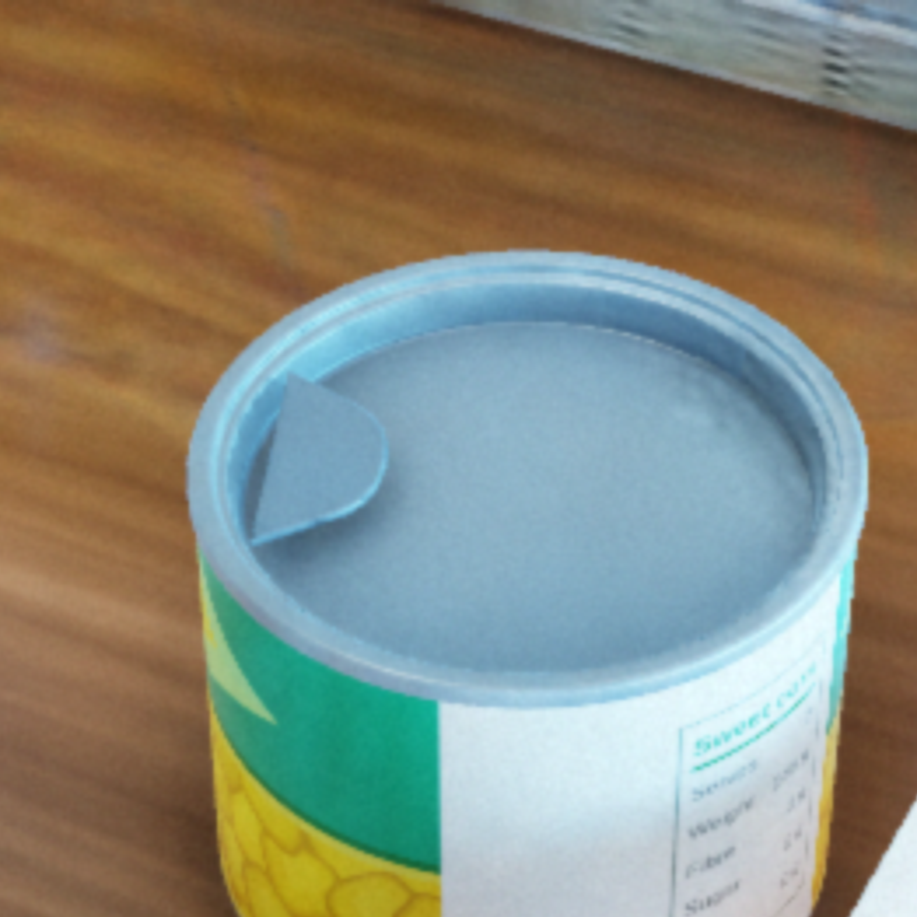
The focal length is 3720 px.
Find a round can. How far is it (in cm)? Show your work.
Location: (708, 855)
Edge pixels: (217, 806), (832, 806)
Span in the image = 832 - 217 = 615 px
Real span ≈ 6.2 cm
Depth = focal length · real span / span in the image = 3720 · 6.2 / 615 = 37.5 cm
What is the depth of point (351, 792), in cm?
35.6
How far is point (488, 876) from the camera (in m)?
0.356
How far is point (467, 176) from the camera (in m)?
0.483
